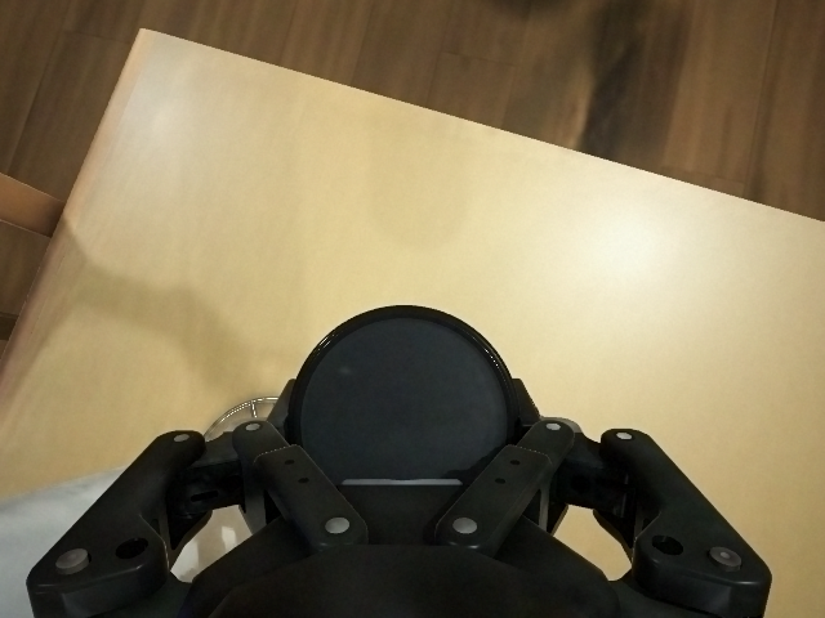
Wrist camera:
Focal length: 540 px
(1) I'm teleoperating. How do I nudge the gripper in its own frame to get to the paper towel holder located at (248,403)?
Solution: Left by 12.4 cm / down by 9.3 cm / forward by 18.8 cm.
